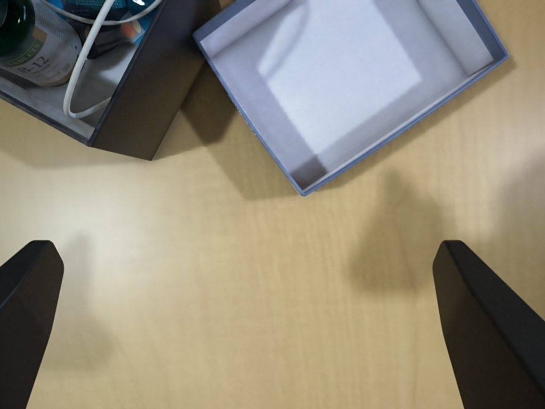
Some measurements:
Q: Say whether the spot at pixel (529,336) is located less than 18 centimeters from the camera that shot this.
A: Yes.
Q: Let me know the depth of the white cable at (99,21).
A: Roughly 18.7 centimeters.
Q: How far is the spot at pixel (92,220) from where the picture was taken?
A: Roughly 34.3 centimeters.
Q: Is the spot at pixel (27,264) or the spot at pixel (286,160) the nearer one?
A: The spot at pixel (27,264).
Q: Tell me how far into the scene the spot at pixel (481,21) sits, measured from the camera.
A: Roughly 28.1 centimeters.
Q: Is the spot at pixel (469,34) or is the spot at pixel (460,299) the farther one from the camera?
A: The spot at pixel (469,34).
